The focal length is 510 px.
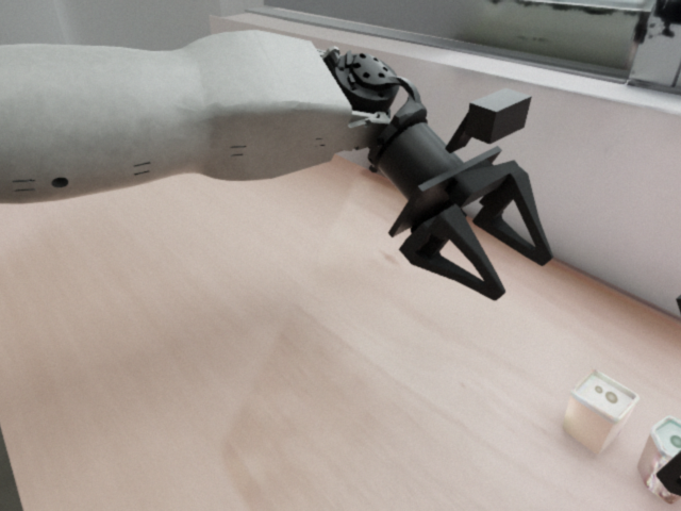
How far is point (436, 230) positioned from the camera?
397 mm

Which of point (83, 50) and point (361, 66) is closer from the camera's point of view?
point (83, 50)

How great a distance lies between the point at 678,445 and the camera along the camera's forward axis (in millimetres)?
411

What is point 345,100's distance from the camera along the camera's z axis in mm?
420

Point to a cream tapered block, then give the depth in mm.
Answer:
(607, 414), 428 mm

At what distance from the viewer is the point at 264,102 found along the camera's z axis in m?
0.374

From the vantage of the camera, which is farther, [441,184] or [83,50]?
[441,184]

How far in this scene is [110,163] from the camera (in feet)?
1.117

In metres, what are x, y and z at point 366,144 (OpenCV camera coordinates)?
(0.024, -0.101, 0.470)

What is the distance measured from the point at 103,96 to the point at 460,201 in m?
0.275

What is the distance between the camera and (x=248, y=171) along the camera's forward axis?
42.7 cm

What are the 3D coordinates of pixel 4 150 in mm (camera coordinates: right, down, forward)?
(-203, -64, 301)

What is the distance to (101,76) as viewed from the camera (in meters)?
0.327

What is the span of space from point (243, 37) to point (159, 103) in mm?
102

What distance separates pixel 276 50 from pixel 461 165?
17.7 centimetres

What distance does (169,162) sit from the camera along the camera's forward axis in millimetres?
370

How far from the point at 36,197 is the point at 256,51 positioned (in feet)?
0.642

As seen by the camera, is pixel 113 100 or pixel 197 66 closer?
pixel 113 100
